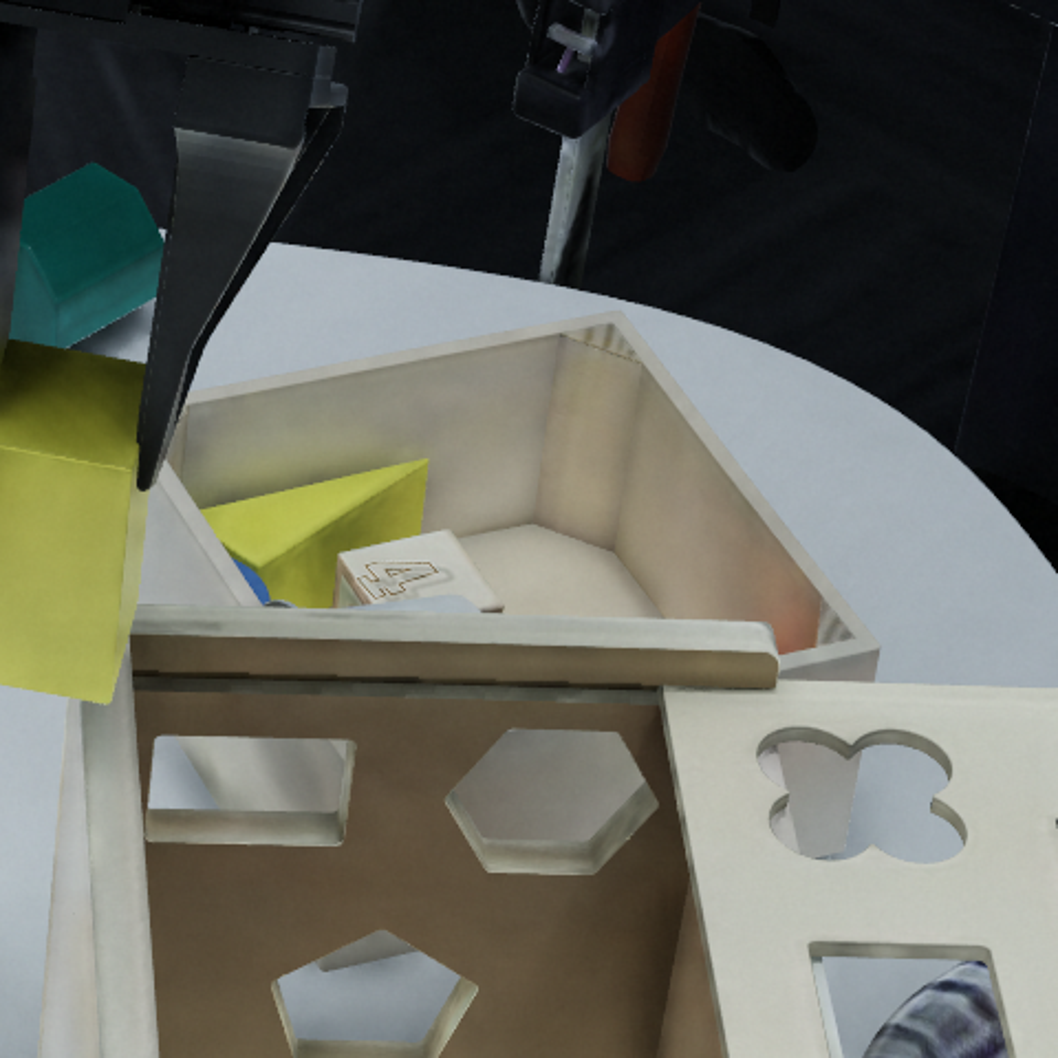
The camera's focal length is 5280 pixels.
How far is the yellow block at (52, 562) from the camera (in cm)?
101.6
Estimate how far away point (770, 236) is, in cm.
261.7
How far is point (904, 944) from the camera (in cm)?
99.8
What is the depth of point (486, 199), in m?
2.622
